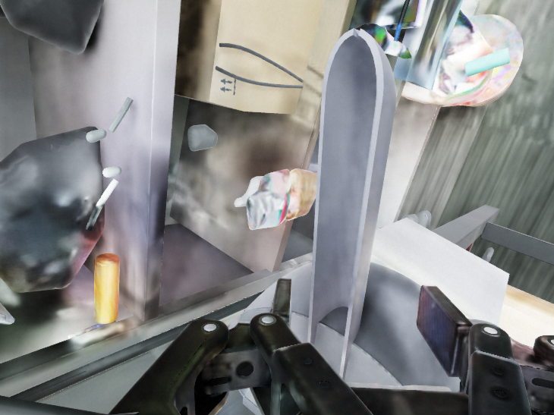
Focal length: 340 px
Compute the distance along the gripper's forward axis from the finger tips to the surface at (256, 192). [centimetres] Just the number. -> 38.7
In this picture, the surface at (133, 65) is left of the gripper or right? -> left
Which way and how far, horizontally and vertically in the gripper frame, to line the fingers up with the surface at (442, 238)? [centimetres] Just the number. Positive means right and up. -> (12.7, -3.1)
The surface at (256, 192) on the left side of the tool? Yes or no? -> Yes
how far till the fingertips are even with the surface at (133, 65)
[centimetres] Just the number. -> 30.8
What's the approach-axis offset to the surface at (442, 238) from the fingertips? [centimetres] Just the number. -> 20.6
